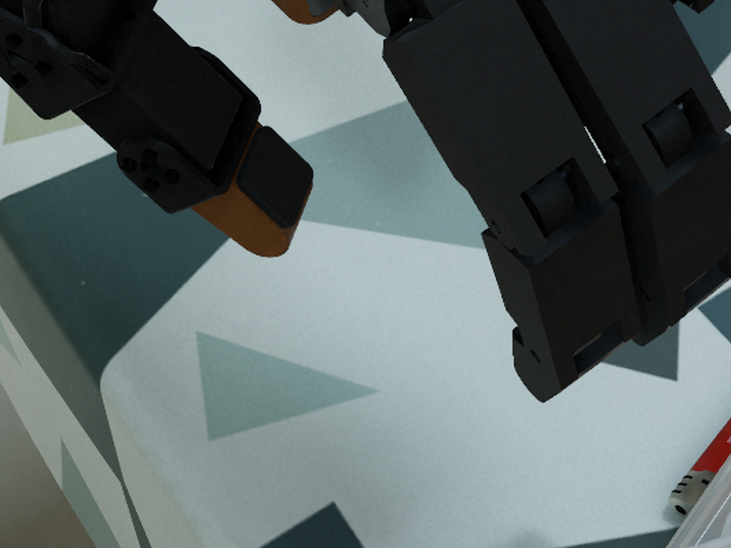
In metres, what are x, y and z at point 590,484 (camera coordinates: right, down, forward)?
(0.076, 0.072, 0.585)

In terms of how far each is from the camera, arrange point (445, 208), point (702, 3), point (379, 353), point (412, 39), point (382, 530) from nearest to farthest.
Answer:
1. point (412, 39)
2. point (702, 3)
3. point (382, 530)
4. point (379, 353)
5. point (445, 208)

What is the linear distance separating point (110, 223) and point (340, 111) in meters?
0.10

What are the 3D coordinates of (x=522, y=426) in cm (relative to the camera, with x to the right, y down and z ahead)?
(5.5, 5.3, 60.0)

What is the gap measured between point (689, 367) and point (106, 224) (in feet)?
0.74

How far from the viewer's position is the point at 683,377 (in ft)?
2.00

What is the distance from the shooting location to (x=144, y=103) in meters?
0.44

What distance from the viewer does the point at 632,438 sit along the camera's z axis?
595 mm

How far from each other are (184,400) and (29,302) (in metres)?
0.09

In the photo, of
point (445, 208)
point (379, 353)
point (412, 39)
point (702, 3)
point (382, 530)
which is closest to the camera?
point (412, 39)

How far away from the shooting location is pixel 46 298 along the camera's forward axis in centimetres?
64.4

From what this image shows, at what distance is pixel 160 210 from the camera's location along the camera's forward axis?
662mm

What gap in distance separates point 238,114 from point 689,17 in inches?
12.14

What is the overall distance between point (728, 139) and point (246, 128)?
0.14 m

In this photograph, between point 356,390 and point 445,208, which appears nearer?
point 356,390

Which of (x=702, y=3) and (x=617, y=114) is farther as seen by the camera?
(x=702, y=3)

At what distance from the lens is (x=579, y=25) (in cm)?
35.7

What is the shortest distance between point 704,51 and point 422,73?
0.39 metres

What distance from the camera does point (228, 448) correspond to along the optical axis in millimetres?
598

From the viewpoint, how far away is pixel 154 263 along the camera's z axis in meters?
0.65

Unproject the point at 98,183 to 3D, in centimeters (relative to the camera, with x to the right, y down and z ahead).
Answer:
(-10.3, -3.5, 67.1)

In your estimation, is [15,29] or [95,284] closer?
[15,29]

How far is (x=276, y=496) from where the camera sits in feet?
1.92
